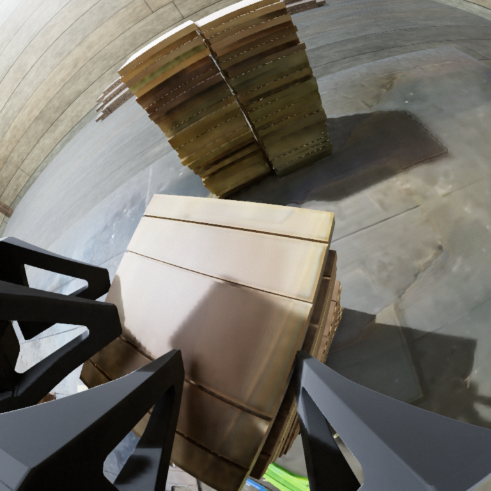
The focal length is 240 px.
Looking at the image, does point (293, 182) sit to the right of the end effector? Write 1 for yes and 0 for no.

1

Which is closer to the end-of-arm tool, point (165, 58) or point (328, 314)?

Point (328, 314).

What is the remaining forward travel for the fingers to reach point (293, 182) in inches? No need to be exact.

15 inches.

